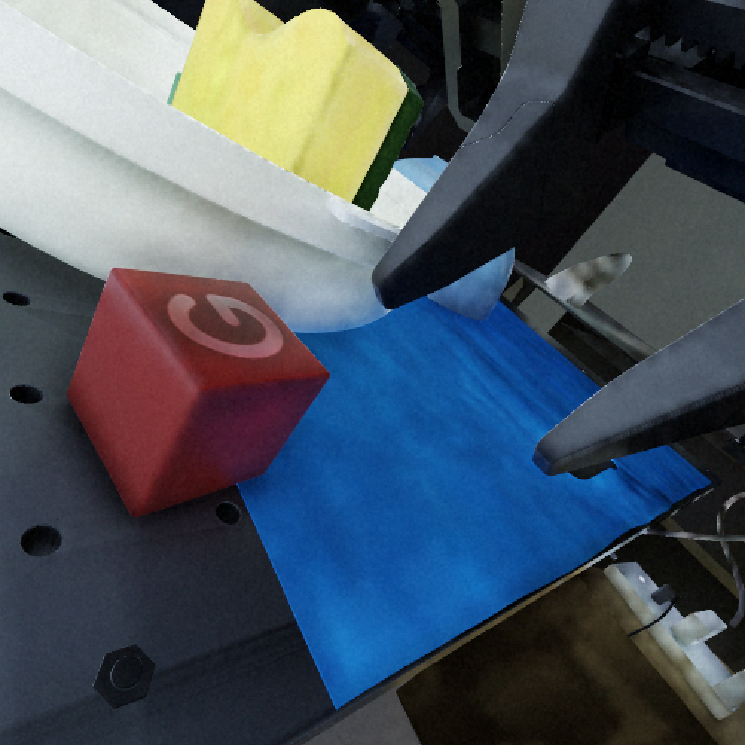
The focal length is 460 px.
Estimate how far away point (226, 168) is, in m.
0.082
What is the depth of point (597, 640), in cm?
66.1
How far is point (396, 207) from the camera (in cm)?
22.9
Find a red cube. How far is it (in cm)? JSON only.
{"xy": [171, 365], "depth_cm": 6.5}
